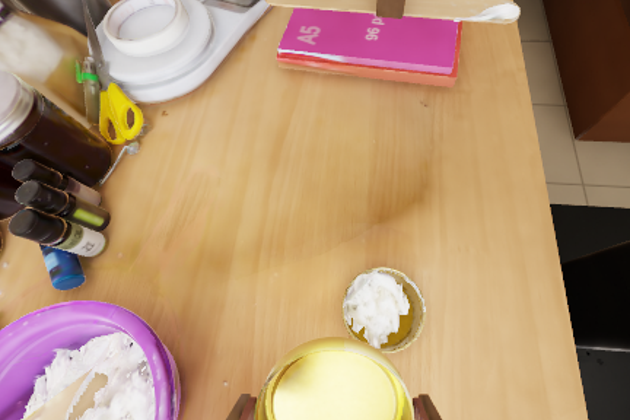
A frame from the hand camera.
The off-center distance of the purple bowl near (3, 395) from the gripper centerline is 23.8 cm to the left.
Aligning the fingers with the white kitchen scale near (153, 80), as seen in the wrist camera, takes a vertical move of 22.6 cm up.
From where the picture was taken, the white kitchen scale is about 30.7 cm away.
